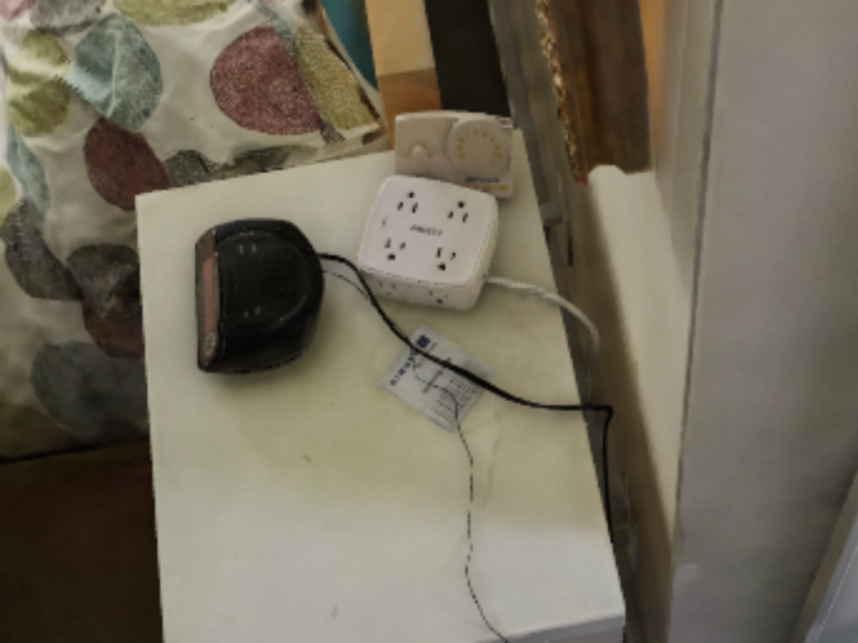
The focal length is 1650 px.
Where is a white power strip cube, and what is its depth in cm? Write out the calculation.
Location: (418, 223)
Edges: (365, 227), (489, 258)
Size in the image = √((489 − 365)² + (258 − 227)²) = 128 px
Physical size ≈ 11.1 cm
Distance = focal length × physical size ÷ size in the image = 1650 × 11.1 ÷ 128 = 143.1 cm
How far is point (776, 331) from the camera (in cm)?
100.9
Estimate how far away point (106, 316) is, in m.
1.76
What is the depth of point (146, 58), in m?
1.63
